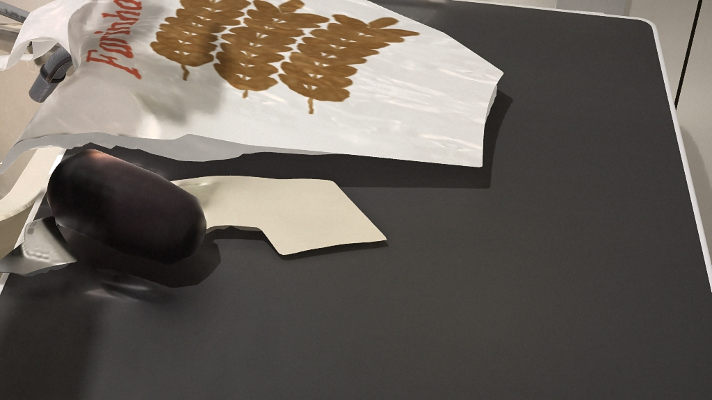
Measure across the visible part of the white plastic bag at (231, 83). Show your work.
Real size ≈ 40.4 cm
Endpoints: (58, 86), (499, 80)
Apparent size = √((499 − 58)² + (86 − 80)²) = 441 px
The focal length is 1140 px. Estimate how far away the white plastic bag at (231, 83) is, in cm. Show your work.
Depth = focal length × real size / apparent size = 1140 × 40.4 / 441 = 104.4 cm
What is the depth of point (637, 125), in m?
1.100
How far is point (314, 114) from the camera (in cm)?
99.4
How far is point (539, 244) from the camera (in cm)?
96.4
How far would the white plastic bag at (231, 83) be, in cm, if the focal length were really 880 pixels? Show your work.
Depth = focal length × real size / apparent size = 880 × 40.4 / 441 = 80.6 cm
